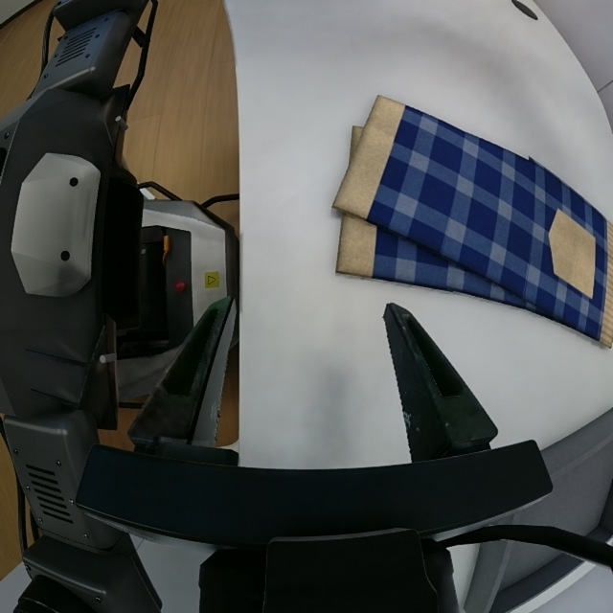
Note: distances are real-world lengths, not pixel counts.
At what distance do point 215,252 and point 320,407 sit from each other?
0.529 meters

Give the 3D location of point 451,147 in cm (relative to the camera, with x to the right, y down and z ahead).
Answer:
(11.4, -12.4, 19.4)

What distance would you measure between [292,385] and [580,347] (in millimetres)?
276

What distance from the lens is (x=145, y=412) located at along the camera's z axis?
6.9cm

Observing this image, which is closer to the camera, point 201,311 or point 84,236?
point 84,236

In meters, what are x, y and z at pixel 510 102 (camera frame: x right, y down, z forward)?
(0.216, -0.216, 0.212)

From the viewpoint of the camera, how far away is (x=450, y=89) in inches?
8.16

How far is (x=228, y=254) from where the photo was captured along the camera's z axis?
64.8 cm

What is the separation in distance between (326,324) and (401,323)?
3.27 inches

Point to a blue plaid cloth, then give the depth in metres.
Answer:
(423, 204), 0.189 metres

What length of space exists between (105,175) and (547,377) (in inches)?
16.71

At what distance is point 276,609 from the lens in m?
0.023

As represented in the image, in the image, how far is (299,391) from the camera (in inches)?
7.43

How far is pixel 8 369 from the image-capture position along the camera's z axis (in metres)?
0.135

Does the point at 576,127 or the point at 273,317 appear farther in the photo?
the point at 576,127

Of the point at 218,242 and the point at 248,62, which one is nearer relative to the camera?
the point at 248,62

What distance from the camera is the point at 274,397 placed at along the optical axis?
18.8 cm

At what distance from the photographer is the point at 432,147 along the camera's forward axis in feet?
0.631
